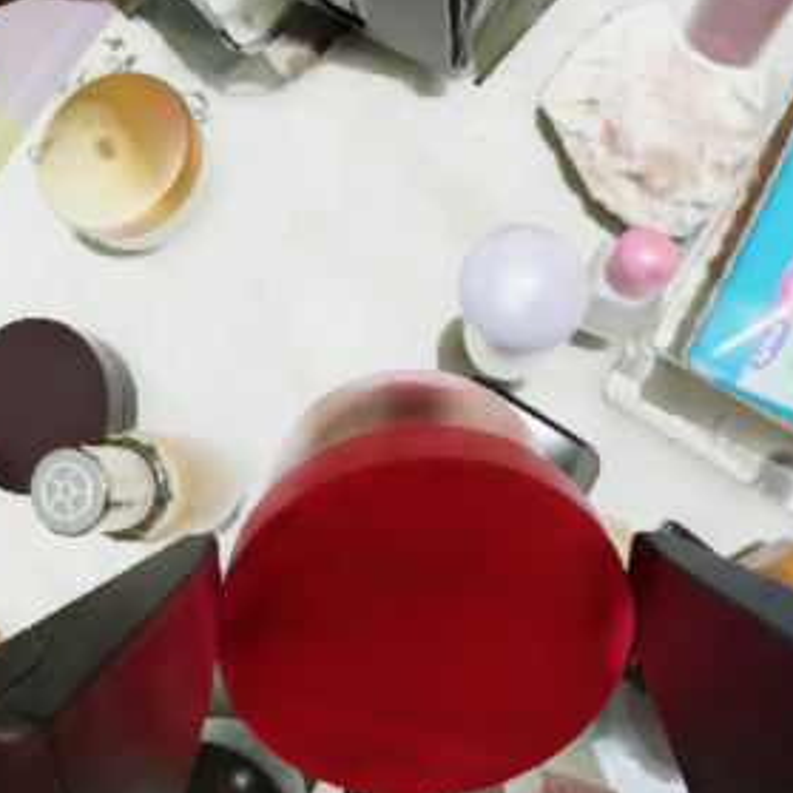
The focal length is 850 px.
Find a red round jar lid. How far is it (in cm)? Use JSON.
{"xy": [473, 615], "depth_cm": 10.3}
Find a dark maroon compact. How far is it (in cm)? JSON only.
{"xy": [27, 396], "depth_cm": 32.4}
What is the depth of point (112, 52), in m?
0.362
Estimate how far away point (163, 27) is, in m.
0.350
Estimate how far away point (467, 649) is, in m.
0.105
